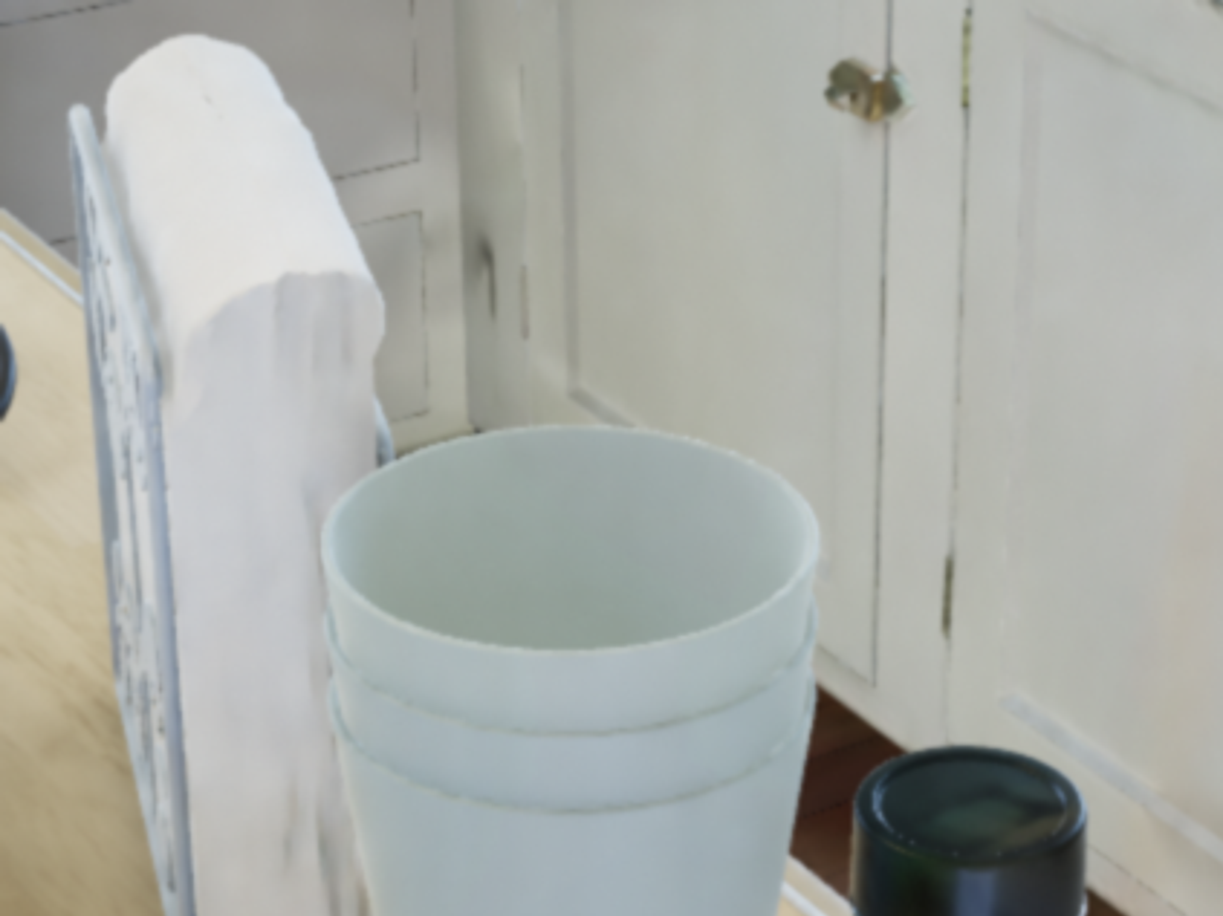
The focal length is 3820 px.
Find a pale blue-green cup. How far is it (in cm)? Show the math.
Location: (634, 905)
Endpoints: (370, 895), (780, 888)
Apparent size = √((780 - 370)² + (895 - 888)²) = 410 px
Physical size ≈ 7.5 cm
Distance = focal length × physical size / apparent size = 3820 × 7.5 / 410 = 69.9 cm
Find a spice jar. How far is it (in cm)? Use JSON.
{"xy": [949, 908], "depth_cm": 70.2}
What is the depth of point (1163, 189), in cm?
216.2
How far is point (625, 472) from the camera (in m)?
0.731
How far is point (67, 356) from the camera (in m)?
1.131
